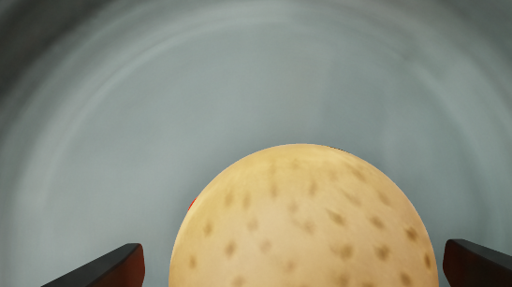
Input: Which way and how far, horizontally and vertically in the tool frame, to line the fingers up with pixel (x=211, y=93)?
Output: 29 millimeters left, 41 millimeters up
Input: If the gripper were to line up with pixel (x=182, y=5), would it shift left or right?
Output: left
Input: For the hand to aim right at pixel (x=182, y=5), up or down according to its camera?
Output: up
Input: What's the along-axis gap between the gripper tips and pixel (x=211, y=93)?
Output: 62 millimeters
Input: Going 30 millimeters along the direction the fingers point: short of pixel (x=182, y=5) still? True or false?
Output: true
